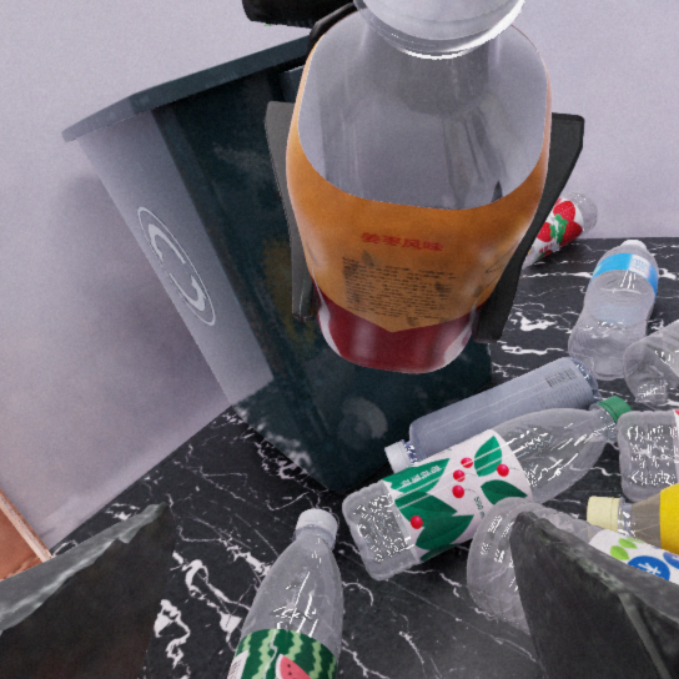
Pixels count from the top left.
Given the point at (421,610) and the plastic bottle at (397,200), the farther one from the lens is the point at (421,610).
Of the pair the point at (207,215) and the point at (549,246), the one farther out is the point at (549,246).
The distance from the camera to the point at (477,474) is 38.7 cm.
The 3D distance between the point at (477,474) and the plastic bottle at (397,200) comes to 30.4 cm.
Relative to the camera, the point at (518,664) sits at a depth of 32.7 cm.
